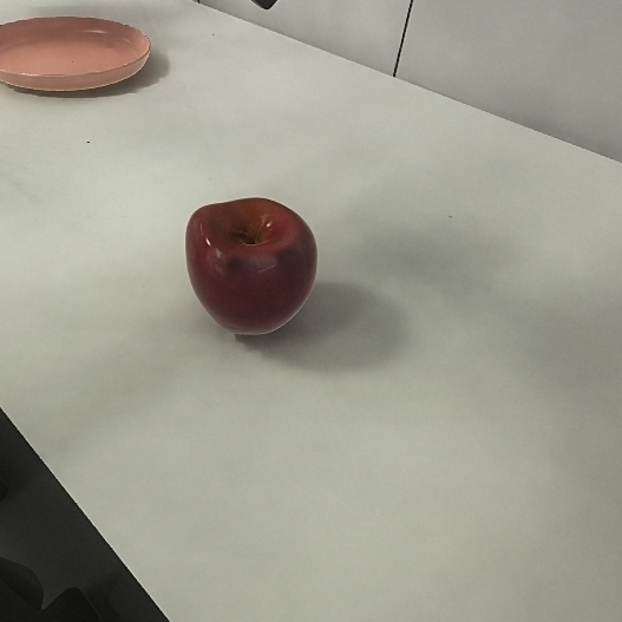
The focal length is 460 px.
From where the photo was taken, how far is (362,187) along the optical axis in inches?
16.99

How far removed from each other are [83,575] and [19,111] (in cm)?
79.1

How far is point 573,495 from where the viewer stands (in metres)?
0.26

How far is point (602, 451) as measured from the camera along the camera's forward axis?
10.81 inches

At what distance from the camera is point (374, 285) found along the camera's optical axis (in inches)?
13.54

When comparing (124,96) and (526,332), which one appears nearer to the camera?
(526,332)

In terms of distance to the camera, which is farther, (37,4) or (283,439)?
(37,4)

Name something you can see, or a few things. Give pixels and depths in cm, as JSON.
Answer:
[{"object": "pink plate", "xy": [59, 51], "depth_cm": 55.8}, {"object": "red apple", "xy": [236, 272], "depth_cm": 22.9}]

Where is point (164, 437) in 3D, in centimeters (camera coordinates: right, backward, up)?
(-7.8, -24.6, -6.7)

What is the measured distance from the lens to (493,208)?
0.43 m

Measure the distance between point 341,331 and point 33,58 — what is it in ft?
1.75

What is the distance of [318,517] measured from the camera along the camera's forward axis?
0.754ft

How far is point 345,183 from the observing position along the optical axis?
43.2 centimetres

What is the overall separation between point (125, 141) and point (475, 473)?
0.41 m

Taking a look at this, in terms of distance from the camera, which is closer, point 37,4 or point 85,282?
point 85,282

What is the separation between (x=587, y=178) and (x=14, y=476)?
110.5 cm

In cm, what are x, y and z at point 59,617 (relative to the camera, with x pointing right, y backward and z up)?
(-39.6, -73.6, -48.1)

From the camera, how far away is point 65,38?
58.5cm
